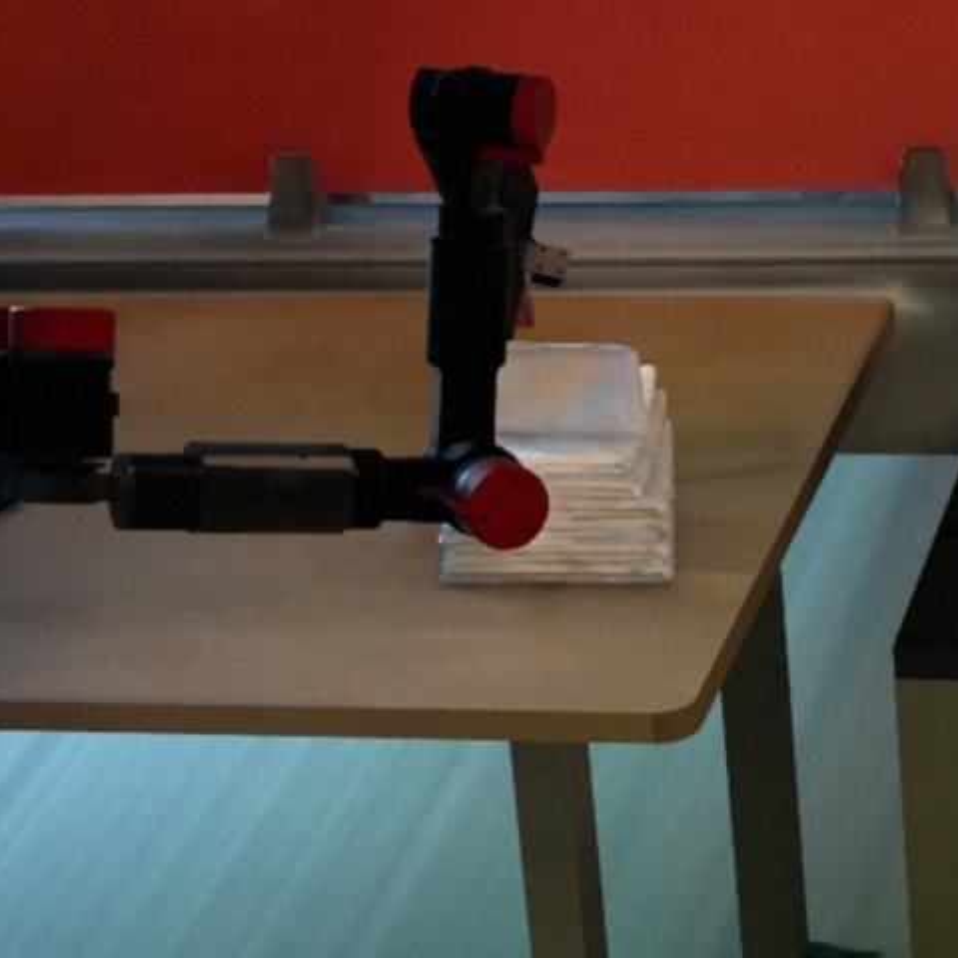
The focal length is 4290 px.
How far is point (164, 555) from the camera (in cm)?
353.3
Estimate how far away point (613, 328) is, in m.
3.963
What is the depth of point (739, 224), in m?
4.050
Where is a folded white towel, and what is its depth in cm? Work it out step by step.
Position in the image: (567, 392)
Endpoints: (571, 435), (574, 343)
Size in the image = sqrt((574 - 571)^2 + (435 - 343)^2) = 92 px
Physical size: about 7.7 cm
Distance from the camera = focal length * physical size / size in the image = 4290 * 7.7 / 92 = 359.1 cm
